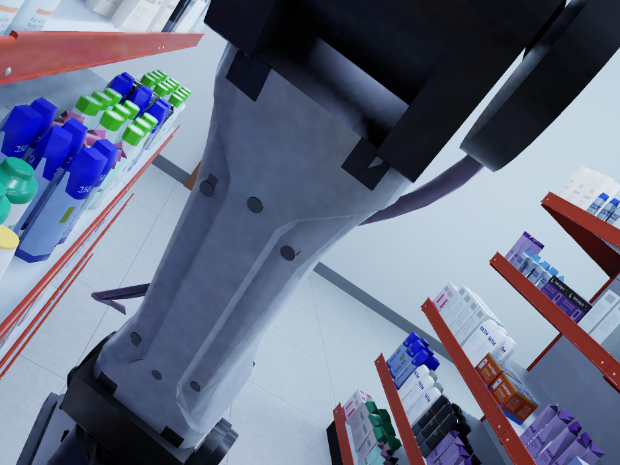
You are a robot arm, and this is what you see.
1. Identify whichever of the surface at column 204, row 376 and the surface at column 441, row 129 lies farther from the camera.
The surface at column 204, row 376 lies farther out.
2. how far away is the surface at column 478, row 43 from the camera in this shot
[millimetres]
Approximately 121 mm.
3. For my depth test, please say which of the surface at column 151, row 425 and the surface at column 310, row 235 is the farther object.
The farther one is the surface at column 151, row 425.
4. How far away from the viewer does the surface at column 301, row 25 sit? [millimetres]
About 165 mm.
5. How far is the surface at column 171, row 445 from me, looking through this camera? [millimetres]
I'd say 276 mm.
